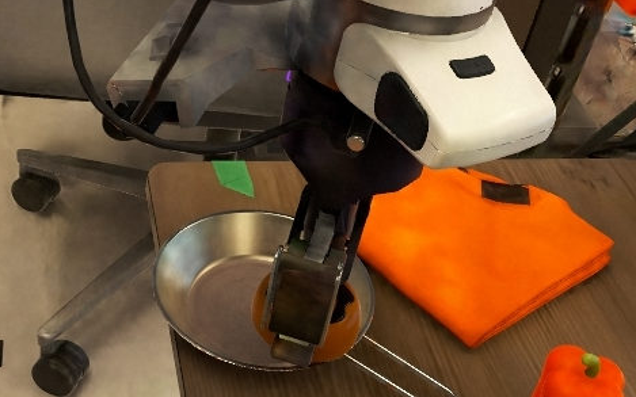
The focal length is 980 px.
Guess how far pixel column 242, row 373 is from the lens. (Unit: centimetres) 58 centimeters
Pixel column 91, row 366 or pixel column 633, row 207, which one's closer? Pixel column 633, row 207
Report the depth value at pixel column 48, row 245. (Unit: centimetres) 157 centimeters
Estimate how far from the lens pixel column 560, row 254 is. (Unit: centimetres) 69 centimeters
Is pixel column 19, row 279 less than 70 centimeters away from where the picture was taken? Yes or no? No
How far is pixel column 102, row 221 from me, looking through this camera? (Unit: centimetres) 164 centimeters
